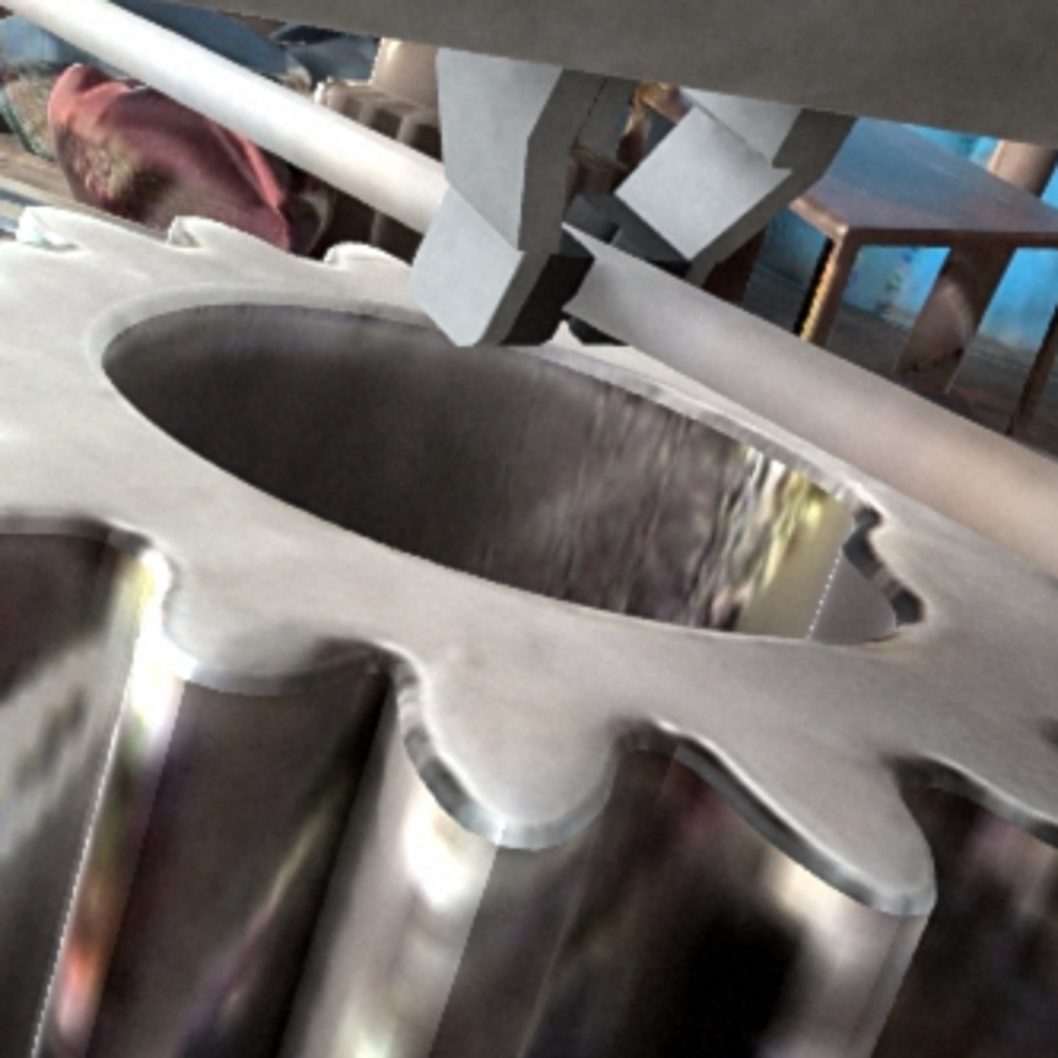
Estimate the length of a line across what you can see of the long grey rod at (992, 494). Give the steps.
Actual size ≈ 1.1 cm
Edge pixels: (972, 532), (1019, 445)
Size in pixels = √((1019 - 972)² + (532 - 445)²) = 99 px
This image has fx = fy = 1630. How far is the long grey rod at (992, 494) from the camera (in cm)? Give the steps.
Distance = focal length × actual size / size in pixels = 1630 × 1.1 / 99 = 18.1 cm
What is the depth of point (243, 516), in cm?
20.4
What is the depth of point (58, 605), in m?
0.192
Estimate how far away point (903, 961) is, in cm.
16.2
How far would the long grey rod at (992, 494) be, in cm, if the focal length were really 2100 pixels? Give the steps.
Distance = focal length × actual size / size in pixels = 2100 × 1.1 / 99 = 23.3 cm
